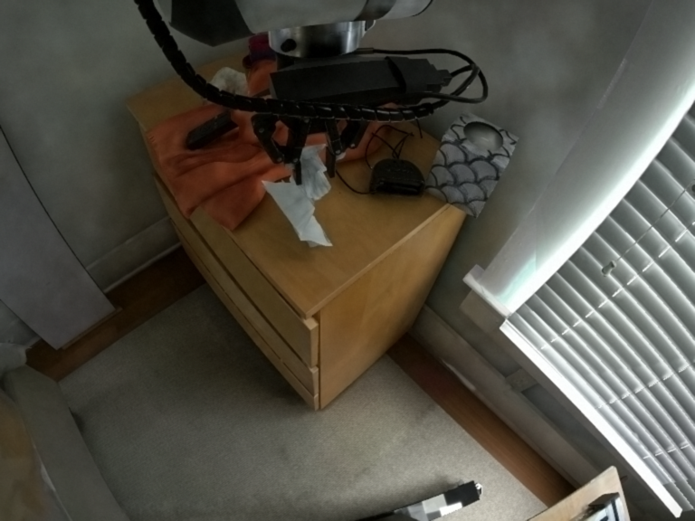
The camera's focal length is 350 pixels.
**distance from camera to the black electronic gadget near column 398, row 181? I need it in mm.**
~582 mm

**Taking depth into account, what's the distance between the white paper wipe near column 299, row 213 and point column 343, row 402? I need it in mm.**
~844 mm

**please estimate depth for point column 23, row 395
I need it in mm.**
~625 mm

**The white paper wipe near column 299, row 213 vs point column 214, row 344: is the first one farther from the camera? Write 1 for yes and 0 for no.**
0

